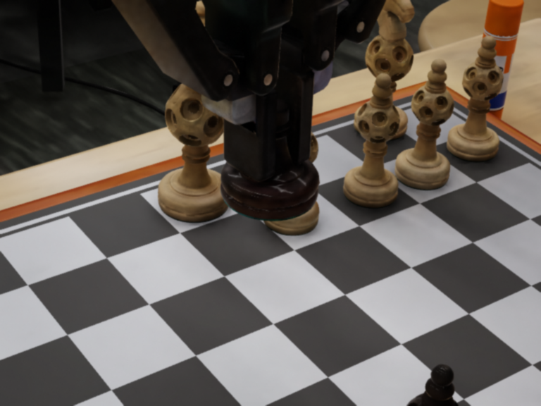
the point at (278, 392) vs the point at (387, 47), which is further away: The point at (387, 47).
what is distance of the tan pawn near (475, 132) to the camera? 611 mm.
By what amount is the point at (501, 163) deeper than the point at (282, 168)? 205 mm.
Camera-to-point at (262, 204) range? 404 mm.
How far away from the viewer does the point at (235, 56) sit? 370 mm.
